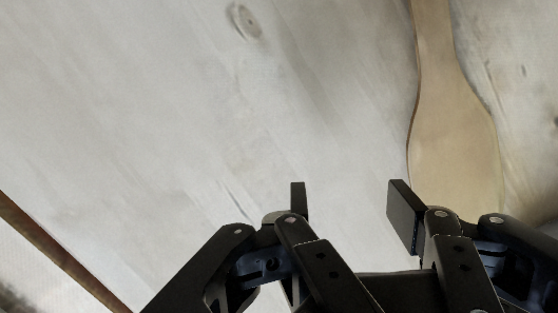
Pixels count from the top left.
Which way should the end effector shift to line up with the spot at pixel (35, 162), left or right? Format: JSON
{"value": "left"}
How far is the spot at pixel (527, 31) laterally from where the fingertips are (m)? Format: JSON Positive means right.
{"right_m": 0.114}
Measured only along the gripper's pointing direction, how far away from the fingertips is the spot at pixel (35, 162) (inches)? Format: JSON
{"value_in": 1.7}
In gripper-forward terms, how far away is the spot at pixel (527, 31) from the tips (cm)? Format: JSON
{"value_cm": 4.5}
